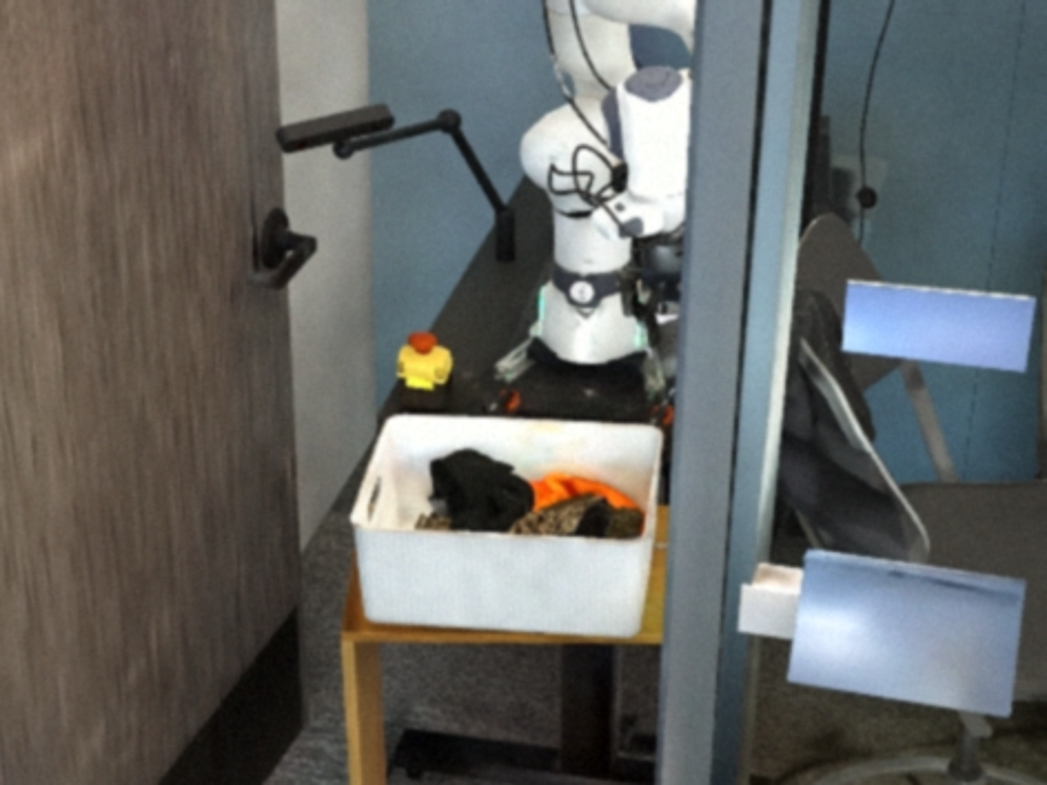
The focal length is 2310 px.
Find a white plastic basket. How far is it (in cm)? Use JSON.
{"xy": [471, 586], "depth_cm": 299.2}
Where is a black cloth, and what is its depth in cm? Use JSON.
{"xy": [484, 502], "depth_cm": 312.8}
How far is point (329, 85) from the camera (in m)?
4.152
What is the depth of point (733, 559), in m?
2.226
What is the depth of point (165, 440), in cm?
321.6
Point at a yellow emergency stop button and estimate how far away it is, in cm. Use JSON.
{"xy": [433, 362], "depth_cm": 336.5}
